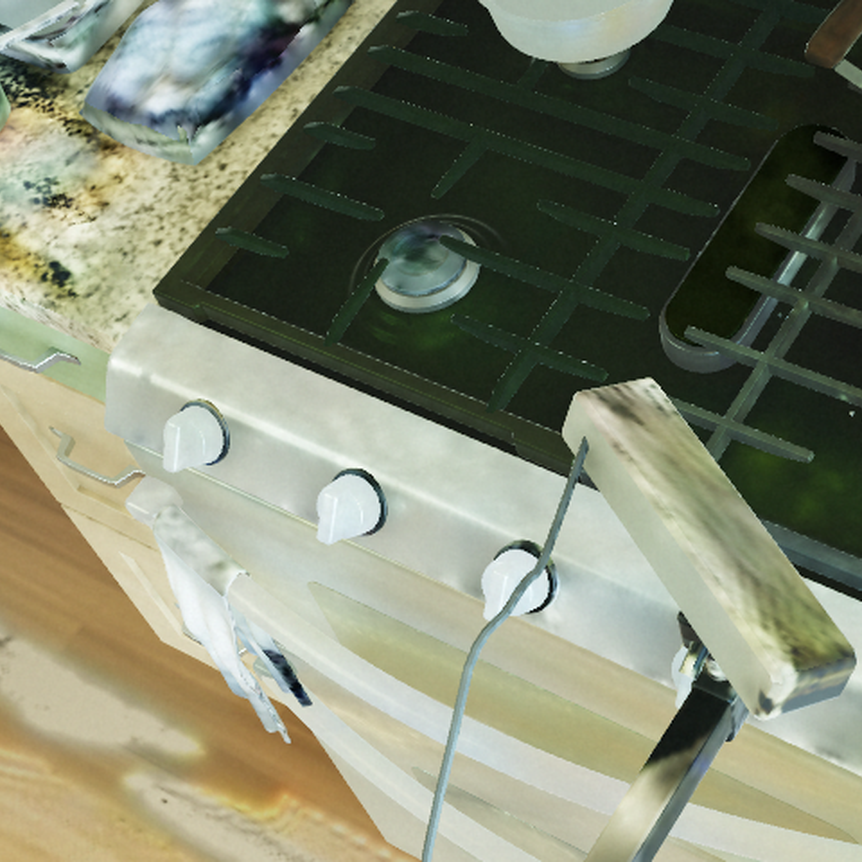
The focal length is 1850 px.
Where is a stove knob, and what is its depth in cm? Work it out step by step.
Location: (200, 444)
Edge pixels: (193, 405), (193, 466)
Apparent span = 466 - 405 = 61 px
True span: about 4.3 cm
Depth = focal length * true span / apparent span = 1850 * 4.3 / 61 = 130.4 cm
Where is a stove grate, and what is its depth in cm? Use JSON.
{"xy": [363, 76], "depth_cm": 148.3}
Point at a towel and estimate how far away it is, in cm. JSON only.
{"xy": [209, 611], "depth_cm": 140.3}
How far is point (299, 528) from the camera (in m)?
1.352
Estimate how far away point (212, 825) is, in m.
2.172
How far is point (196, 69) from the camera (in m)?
1.521
